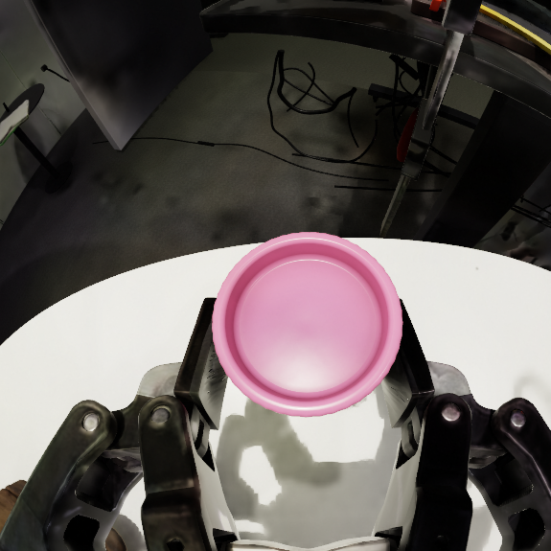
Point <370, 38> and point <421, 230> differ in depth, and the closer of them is point <370, 38>.
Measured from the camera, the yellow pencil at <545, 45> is 86 mm away.
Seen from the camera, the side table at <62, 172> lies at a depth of 1292 mm.
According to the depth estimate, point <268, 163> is 1116 mm from the camera.
